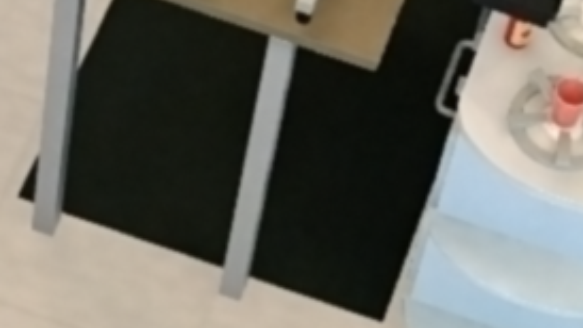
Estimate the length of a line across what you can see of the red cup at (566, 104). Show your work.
Physical size ≈ 6.1 cm
Edges: (556, 125), (579, 79)
Apparent size = sqrt((579 - 556)^2 + (125 - 79)^2) = 51 px
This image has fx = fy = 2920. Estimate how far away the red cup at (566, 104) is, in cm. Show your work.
Distance = focal length * physical size / apparent size = 2920 * 6.1 / 51 = 349.3 cm
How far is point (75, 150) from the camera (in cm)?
391.4
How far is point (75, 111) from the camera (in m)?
3.952
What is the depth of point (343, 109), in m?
4.033
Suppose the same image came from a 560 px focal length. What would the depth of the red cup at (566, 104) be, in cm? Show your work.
Distance = focal length * physical size / apparent size = 560 * 6.1 / 51 = 67.0 cm
